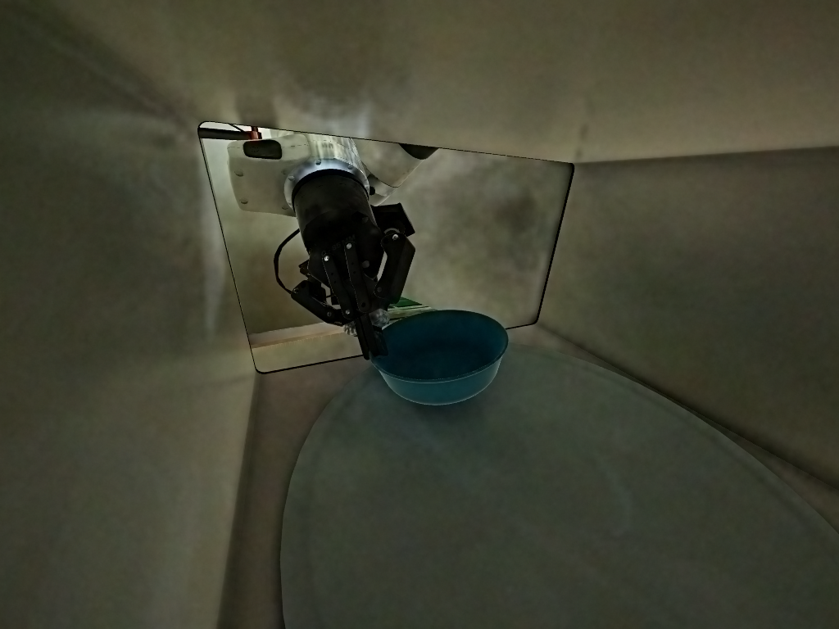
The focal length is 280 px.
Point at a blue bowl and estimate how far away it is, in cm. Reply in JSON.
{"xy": [417, 347], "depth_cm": 28.6}
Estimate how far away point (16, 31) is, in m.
0.06
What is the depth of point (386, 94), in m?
0.12
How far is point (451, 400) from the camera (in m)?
0.20
